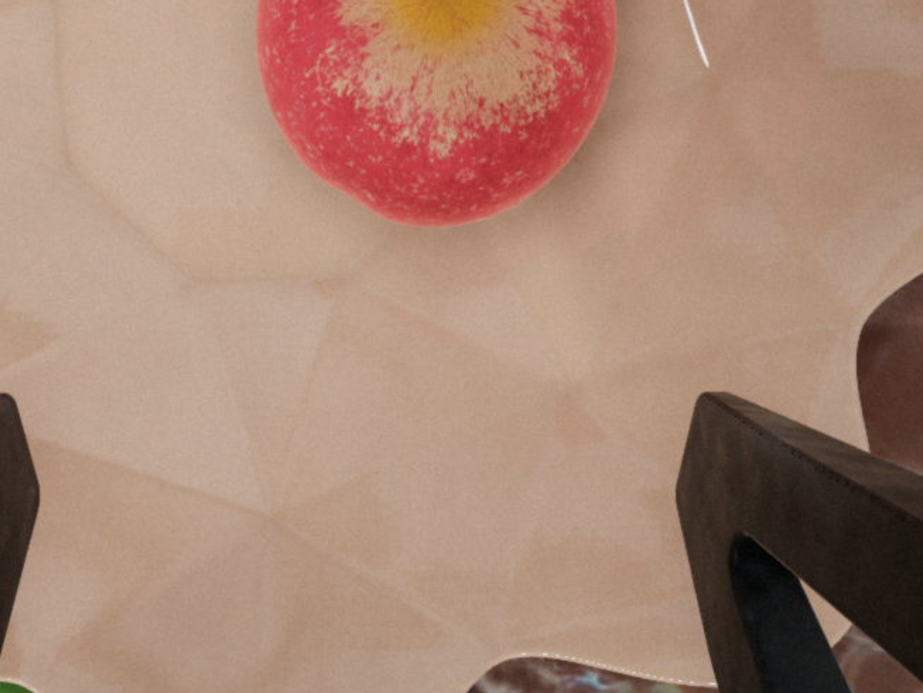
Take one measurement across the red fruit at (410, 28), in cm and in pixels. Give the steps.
Actual size ≈ 5.3 cm
Opposite edges: (256, 28), (615, 28)
Apparent size = 615 - 256 = 359 px
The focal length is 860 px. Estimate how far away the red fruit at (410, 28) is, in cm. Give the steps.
Depth = focal length · actual size / apparent size = 860 · 5.3 / 359 = 12.7 cm
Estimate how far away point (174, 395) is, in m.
0.173
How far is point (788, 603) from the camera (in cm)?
7.6
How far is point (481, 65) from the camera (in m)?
0.118
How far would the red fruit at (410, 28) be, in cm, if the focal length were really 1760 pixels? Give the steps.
Depth = focal length · actual size / apparent size = 1760 · 5.3 / 359 = 26.0 cm
